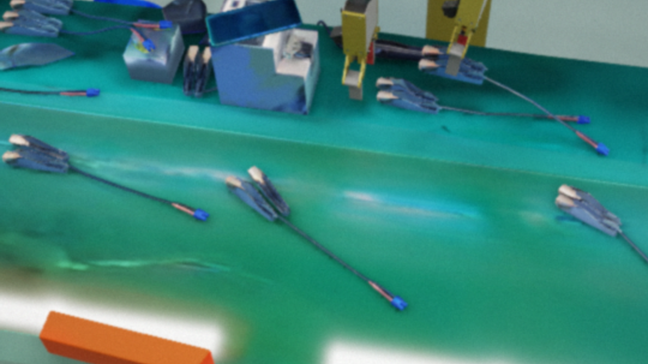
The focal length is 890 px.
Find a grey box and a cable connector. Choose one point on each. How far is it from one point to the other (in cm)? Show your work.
Grey box: at (167, 55), depth: about 178.3 cm
Cable connector: at (469, 72), depth: about 171.4 cm
Gap across the image: about 60.2 cm
Depth gap = 178.3 - 171.4 = 6.9 cm
Straight-line distance = sqrt(gap across the image^2 + depth gap^2) = sqrt(60.2^2 + 6.9^2) = 60.6 cm
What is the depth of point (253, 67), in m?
1.698
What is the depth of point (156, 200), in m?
1.675
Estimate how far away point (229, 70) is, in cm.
171.5
